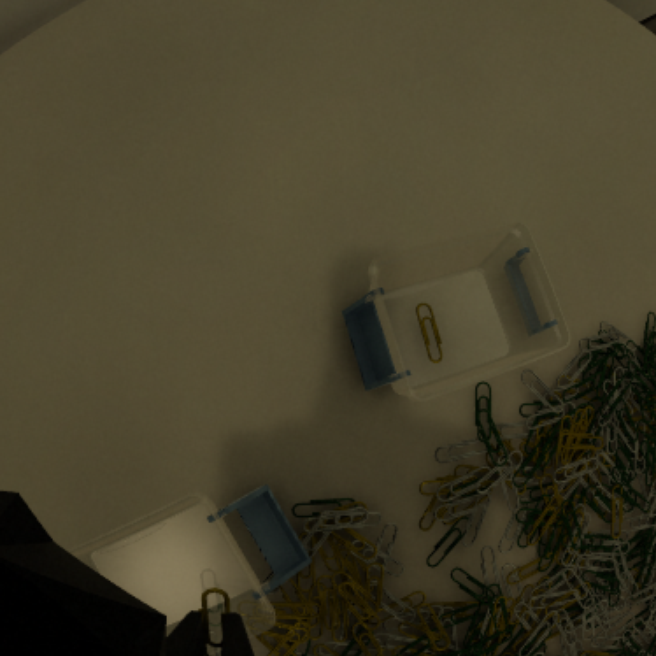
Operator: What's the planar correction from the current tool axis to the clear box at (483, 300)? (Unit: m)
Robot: To line the gripper up with the clear box at (483, 300) in its own frame, it should move 0.121m right and 0.066m up.
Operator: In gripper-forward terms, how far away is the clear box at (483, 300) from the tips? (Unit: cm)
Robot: Only counting the approach direction, the clear box at (483, 300) is forward of the fingertip plane by 13.1cm.
